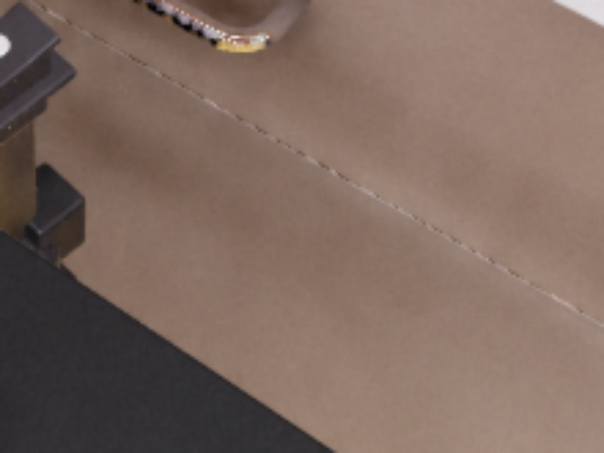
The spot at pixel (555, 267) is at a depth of 61.0 centimetres.
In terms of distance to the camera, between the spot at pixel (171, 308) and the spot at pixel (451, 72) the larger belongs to the spot at pixel (171, 308).
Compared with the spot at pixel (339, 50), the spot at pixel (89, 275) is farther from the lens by 19.7 centimetres.
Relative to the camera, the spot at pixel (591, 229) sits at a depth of 58.7 centimetres.
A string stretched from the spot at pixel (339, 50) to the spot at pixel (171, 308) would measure 20.4 centimetres.
